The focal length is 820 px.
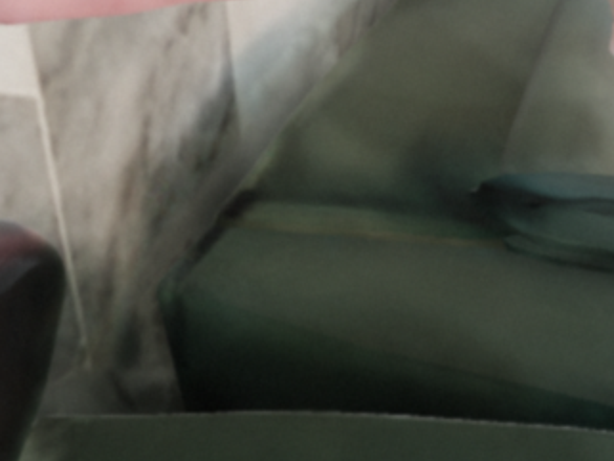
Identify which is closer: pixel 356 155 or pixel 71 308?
pixel 71 308

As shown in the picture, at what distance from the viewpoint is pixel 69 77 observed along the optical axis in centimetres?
64.9

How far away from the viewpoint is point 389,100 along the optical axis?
3.142 feet

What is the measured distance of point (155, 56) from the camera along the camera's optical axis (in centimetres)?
76.0

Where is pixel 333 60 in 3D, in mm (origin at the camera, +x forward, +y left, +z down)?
(1201, -40, -251)

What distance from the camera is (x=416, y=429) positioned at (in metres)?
0.54

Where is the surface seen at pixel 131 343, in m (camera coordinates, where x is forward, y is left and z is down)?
(0.760, 0.161, 0.103)

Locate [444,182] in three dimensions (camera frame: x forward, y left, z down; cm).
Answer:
(78.8, -13.4, -4.6)

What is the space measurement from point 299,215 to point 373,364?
20.1 cm

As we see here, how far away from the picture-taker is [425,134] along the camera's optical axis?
2.869ft

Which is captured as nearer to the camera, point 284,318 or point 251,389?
point 284,318

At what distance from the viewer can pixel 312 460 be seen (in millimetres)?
519

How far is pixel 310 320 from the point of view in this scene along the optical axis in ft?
2.17

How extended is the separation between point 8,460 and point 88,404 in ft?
2.15

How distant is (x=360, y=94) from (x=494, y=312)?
0.43 metres

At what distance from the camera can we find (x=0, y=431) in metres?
0.08

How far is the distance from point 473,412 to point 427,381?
0.04 m

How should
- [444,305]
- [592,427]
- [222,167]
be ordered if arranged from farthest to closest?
[222,167] > [444,305] > [592,427]

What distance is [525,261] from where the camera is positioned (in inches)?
26.85

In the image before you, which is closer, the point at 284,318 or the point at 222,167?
the point at 284,318

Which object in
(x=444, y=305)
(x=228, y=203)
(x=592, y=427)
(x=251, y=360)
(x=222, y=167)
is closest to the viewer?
(x=592, y=427)

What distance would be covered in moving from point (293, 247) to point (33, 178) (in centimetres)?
24.0

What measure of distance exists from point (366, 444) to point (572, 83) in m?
0.52
